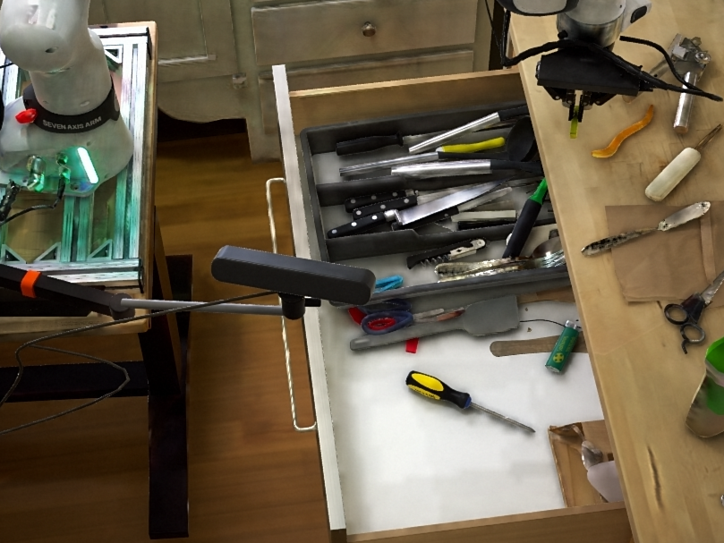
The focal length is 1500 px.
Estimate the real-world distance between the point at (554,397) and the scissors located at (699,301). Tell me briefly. Roughly 0.27 m.
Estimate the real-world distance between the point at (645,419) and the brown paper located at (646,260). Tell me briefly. Roughly 0.25 m.
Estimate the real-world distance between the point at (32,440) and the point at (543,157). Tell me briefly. Roughly 1.28 m.
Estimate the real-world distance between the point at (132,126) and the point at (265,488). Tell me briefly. Roughly 0.86 m.
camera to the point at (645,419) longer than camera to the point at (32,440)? Nope.
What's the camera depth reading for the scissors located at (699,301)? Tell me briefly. 2.02 m from the camera.
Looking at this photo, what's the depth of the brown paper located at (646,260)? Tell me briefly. The depth is 2.07 m.
